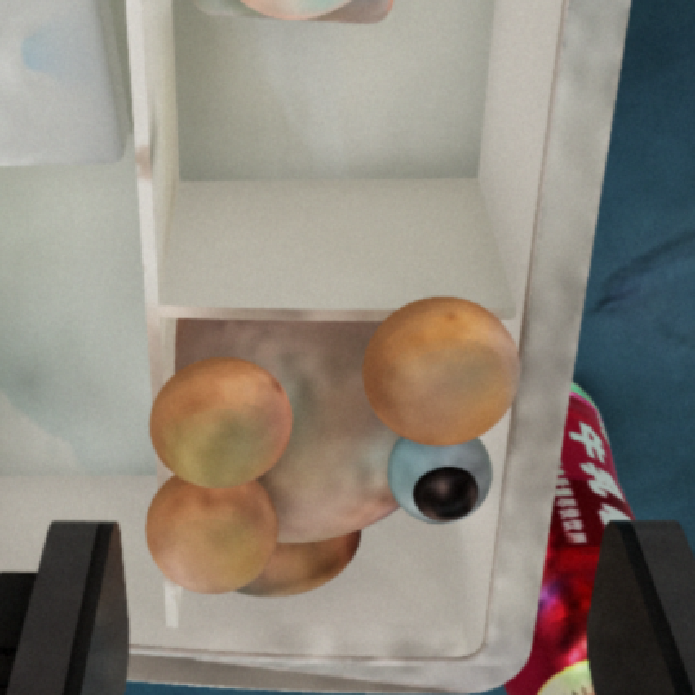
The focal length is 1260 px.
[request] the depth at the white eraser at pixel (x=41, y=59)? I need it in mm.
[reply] About 169 mm.
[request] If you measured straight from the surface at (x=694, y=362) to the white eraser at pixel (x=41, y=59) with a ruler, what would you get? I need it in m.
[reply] About 0.343 m.
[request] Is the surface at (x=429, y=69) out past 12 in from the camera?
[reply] No.
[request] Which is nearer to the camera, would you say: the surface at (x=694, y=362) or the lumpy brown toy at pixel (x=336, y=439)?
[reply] The lumpy brown toy at pixel (x=336, y=439).
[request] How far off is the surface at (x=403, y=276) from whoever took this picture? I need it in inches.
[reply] About 6.7 in.
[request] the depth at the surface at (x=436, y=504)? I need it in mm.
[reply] About 176 mm.
